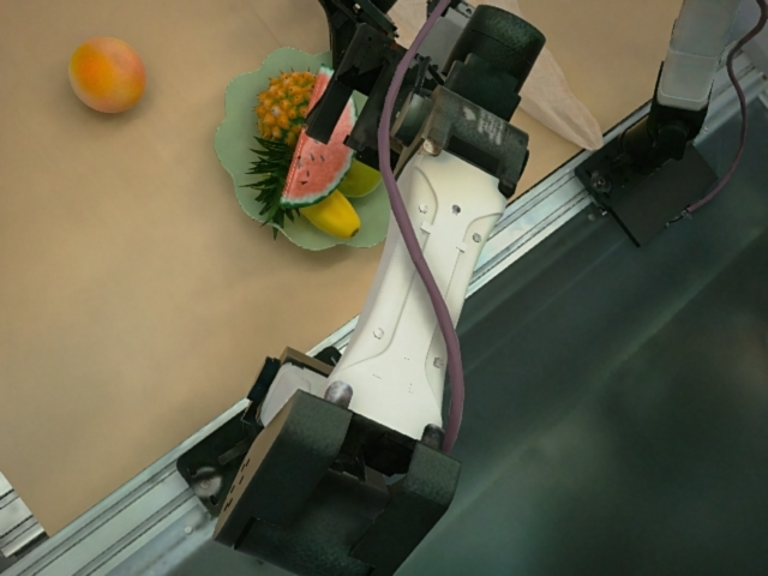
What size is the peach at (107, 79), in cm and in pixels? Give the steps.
Actual size ≈ 7.5 cm
Endpoints: (107, 37), (107, 112)
Size in the image = 112 - 37 = 75 px
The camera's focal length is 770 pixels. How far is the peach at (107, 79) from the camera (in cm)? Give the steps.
Distance from the camera = focal length * actual size / size in the image = 770 * 7.5 / 75 = 77.0 cm
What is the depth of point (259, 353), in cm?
81.4
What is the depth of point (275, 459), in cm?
36.4
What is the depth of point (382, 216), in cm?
85.7
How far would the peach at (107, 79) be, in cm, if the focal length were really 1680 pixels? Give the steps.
Distance from the camera = focal length * actual size / size in the image = 1680 * 7.5 / 75 = 168.0 cm
